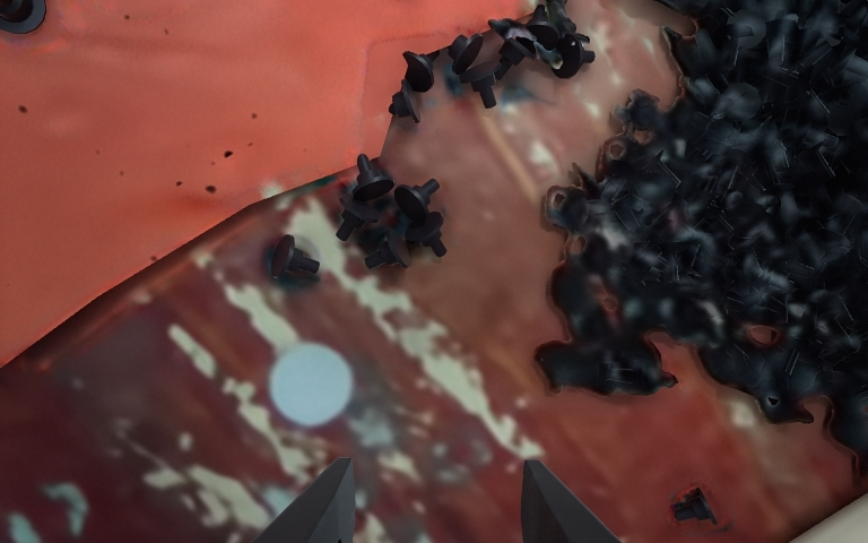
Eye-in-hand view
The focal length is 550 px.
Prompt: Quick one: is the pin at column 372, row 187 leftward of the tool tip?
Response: Yes.

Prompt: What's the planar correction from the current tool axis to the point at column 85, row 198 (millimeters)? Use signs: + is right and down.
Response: -95, -42

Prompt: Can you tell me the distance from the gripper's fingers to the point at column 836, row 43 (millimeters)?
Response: 199

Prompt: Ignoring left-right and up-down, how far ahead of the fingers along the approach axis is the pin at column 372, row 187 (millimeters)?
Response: 83

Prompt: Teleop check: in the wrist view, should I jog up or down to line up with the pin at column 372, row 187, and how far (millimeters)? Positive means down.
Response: -40

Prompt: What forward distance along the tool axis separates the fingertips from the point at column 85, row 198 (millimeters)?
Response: 59

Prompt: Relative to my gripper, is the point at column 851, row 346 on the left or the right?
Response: right

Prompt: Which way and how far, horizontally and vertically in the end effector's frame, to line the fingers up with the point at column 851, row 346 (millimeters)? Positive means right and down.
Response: 157, 25

